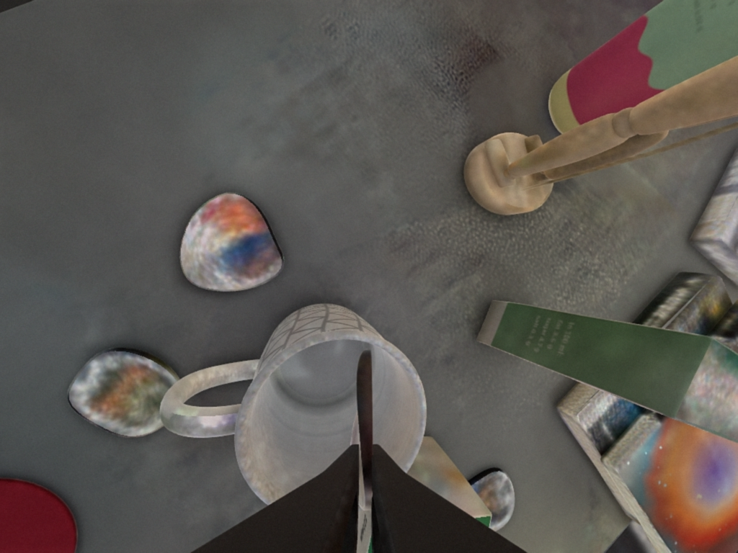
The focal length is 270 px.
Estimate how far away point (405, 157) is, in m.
0.210
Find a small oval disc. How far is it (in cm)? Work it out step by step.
Location: (96, 393)
Opposite edges: (107, 431), (136, 348)
Size in the image = √((136 − 107)² + (431 − 348)²) = 88 px
Actual size ≈ 5.2 cm
Distance = focal length × actual size / size in the image = 270 × 5.2 / 88 = 16.0 cm
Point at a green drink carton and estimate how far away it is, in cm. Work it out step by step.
Location: (638, 376)
Opposite edges: (606, 393), (632, 323)
Size in the image = √((632 − 606)² + (393 − 323)²) = 75 px
Actual size ≈ 3.6 cm
Distance = focal length × actual size / size in the image = 270 × 3.6 / 75 = 13.0 cm
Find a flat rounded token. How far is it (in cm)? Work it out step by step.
Location: (219, 246)
Opposite edges: (206, 202), (244, 289)
Size in the image = √((244 − 206)² + (289 − 202)²) = 95 px
Actual size ≈ 6.0 cm
Distance = focal length × actual size / size in the image = 270 × 6.0 / 95 = 17.1 cm
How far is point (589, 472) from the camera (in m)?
0.268
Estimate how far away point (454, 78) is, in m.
0.218
